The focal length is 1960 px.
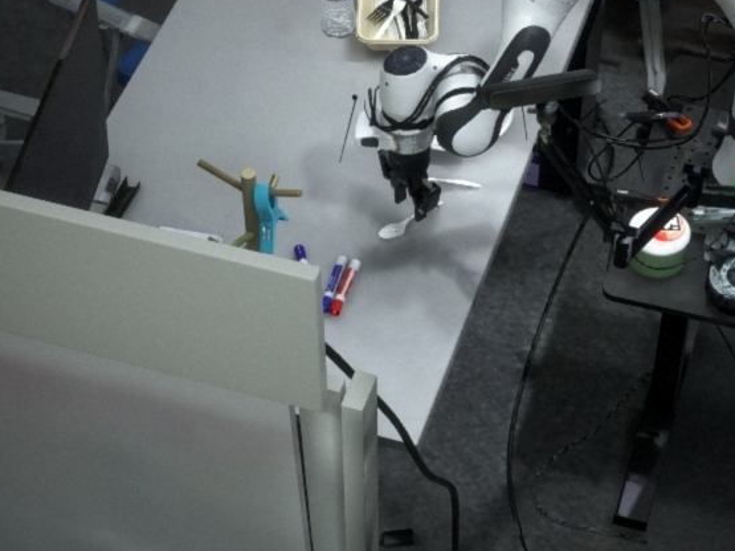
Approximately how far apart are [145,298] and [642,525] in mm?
1960

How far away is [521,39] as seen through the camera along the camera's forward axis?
9.781 feet

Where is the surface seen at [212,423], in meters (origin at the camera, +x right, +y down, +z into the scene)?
(-0.171, 0.163, 2.158)

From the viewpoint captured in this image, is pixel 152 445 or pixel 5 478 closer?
pixel 152 445

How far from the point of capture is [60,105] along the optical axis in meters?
2.911

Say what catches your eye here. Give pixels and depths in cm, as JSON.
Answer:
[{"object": "blue clip", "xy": [264, 205], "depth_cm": 301.1}, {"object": "reel", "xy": [731, 286], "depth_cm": 323.5}]

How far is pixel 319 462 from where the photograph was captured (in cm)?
217.9

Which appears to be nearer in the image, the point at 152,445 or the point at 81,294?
the point at 81,294

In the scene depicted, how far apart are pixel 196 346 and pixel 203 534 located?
14.70 inches

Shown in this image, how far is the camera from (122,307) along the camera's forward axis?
204.9 cm

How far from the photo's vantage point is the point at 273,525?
227.8 cm

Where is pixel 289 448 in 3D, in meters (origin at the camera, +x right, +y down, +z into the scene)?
(-0.086, 0.190, 2.146)

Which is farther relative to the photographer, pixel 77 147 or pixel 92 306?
pixel 77 147

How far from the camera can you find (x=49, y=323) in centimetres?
211.5

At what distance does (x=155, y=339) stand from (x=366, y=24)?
1722 millimetres

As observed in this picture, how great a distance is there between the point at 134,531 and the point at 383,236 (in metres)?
1.087

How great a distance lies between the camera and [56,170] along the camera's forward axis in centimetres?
294.7

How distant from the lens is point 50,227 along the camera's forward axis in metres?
1.984
